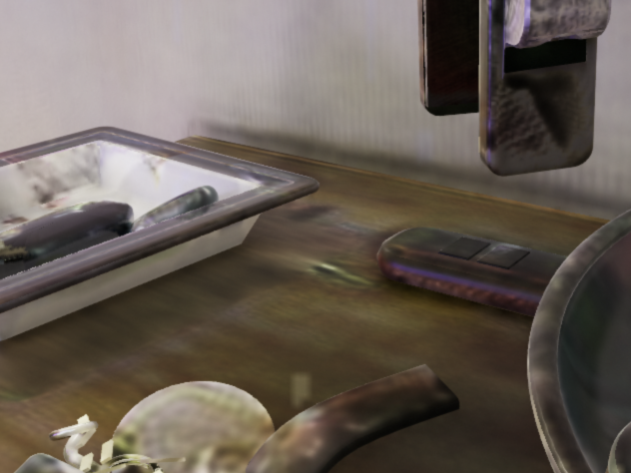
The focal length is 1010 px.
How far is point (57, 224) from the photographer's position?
37.8cm

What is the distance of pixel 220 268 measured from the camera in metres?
0.390

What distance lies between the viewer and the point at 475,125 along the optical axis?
0.462m

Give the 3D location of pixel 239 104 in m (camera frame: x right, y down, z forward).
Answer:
(-0.041, -0.071, 0.545)

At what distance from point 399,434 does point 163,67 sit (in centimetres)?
34.5

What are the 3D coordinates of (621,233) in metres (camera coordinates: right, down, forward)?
(0.085, -0.001, 0.289)

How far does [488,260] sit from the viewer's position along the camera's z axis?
1.177 feet

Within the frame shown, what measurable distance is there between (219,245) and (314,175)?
4.32 inches

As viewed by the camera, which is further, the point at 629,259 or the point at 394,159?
the point at 394,159

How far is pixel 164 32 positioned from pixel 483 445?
1.175ft

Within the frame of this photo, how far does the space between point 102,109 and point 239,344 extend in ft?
1.060

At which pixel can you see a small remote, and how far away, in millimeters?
[524, 272], 350 millimeters

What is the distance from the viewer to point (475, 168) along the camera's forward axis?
1.536ft

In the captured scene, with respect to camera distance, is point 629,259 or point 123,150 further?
point 123,150

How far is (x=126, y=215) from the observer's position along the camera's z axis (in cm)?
39.3

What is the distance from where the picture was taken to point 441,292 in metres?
0.363

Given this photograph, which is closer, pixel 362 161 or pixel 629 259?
pixel 629 259

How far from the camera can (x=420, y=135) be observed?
481 mm
